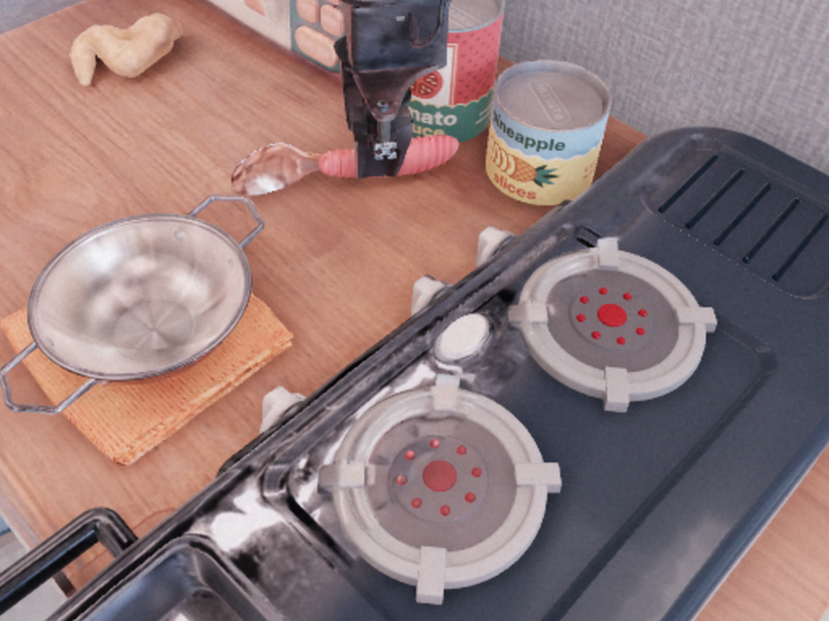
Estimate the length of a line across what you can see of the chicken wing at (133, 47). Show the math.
True span ~ 6.9 cm
Edges: (71, 60), (178, 38)
Span in the image = sqrt((178 - 71)**2 + (60 - 38)**2) = 109 px
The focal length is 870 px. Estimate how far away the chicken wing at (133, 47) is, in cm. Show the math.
Distance = focal length * true span / span in the image = 870 * 6.9 / 109 = 55.1 cm
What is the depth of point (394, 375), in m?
0.366
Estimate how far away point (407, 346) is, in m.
0.372
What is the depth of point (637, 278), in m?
0.403
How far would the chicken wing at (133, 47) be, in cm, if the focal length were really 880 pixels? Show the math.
Distance = focal length * true span / span in the image = 880 * 6.9 / 109 = 55.7 cm
